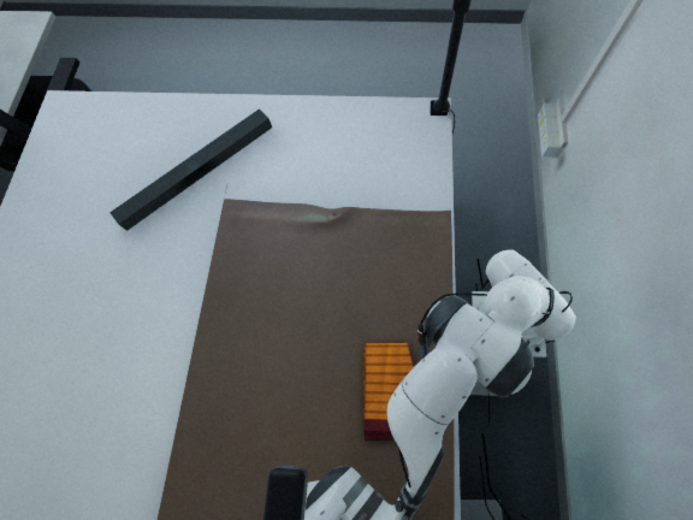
How far off is point (178, 419) from whoever took this picture? Report lengths in meters. Round it. Number only.
Answer: 1.2
camera to point (304, 218) distance pls
Report lengths in meters. Round it. Number only.
Answer: 1.4
Measure point (304, 218) to point (189, 435), straight line. Report lengths in meters. Round it. Number only.
Answer: 0.7
How far does the camera sit from point (248, 301)? Report lengths in meters. Round it. Number only.
Answer: 1.3
